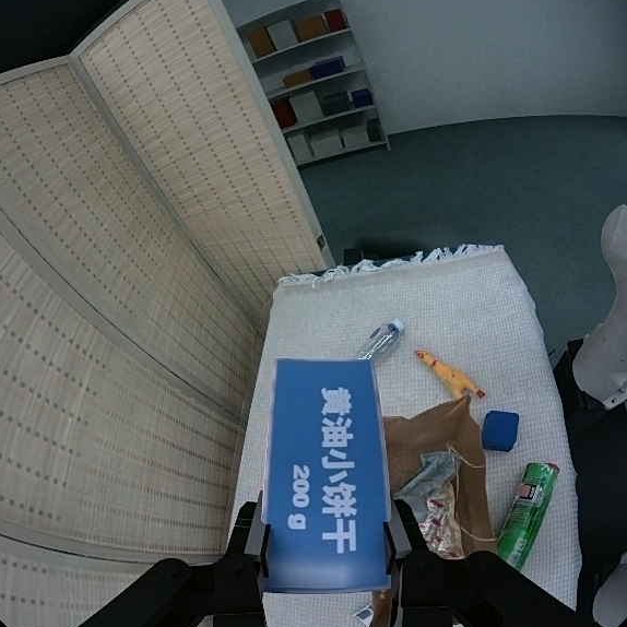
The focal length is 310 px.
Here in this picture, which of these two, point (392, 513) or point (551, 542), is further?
point (551, 542)

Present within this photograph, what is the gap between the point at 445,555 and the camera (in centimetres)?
38.7

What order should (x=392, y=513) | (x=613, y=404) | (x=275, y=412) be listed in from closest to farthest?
(x=392, y=513) → (x=275, y=412) → (x=613, y=404)

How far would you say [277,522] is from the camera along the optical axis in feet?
0.29

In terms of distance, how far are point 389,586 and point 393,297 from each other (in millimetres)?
770

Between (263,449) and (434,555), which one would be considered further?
(263,449)

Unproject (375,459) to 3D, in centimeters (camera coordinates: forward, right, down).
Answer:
(10.4, 2.3, 5.4)

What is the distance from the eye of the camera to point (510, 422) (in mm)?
460

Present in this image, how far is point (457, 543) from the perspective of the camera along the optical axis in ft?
1.31

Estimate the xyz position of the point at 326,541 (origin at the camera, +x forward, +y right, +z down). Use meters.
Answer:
(0.084, 0.004, 0.076)

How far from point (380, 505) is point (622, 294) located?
1.653 feet

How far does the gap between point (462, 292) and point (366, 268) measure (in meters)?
0.30

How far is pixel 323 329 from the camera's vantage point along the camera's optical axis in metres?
0.82

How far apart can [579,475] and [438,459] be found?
0.84 meters

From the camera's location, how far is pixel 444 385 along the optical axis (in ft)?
2.02

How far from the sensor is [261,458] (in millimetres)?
654

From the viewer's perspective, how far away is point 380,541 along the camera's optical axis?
83 millimetres

